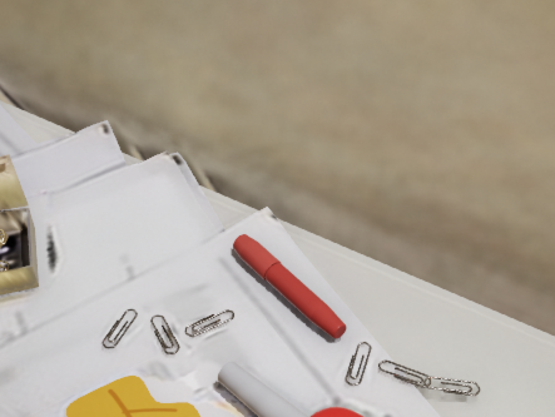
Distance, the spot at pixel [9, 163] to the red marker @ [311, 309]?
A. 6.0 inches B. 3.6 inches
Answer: A
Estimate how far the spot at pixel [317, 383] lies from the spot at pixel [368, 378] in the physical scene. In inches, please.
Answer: 0.8 inches
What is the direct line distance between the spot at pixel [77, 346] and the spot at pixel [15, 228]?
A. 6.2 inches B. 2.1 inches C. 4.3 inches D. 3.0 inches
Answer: D
